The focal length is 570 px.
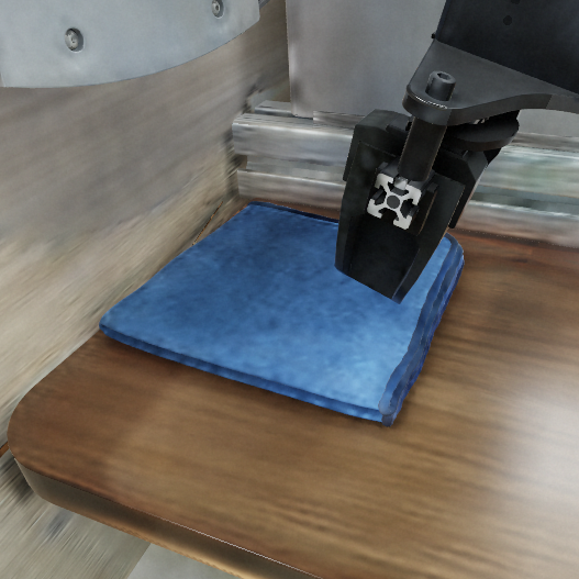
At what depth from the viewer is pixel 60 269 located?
186 millimetres

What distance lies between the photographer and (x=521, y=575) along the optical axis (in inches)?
4.62

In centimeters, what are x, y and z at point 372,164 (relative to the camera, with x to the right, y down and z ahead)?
(1.9, -2.8, 13.0)

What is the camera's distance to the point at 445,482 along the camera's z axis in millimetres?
138

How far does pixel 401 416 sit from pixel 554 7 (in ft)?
0.344

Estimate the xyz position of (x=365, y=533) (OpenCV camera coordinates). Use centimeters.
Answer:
(1.8, 5.7, 12.8)

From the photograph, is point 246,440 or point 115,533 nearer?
point 246,440

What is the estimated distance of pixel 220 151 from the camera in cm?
26.3

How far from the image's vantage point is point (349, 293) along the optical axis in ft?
0.641

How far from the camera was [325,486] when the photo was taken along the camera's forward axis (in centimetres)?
14.0

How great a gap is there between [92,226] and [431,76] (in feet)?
0.425

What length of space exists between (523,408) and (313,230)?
0.368 feet

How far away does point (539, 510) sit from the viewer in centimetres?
13.0

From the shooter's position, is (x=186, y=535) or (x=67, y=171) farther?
(x=67, y=171)

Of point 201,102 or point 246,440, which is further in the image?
point 201,102

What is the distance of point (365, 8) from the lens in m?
0.222

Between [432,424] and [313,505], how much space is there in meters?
0.042
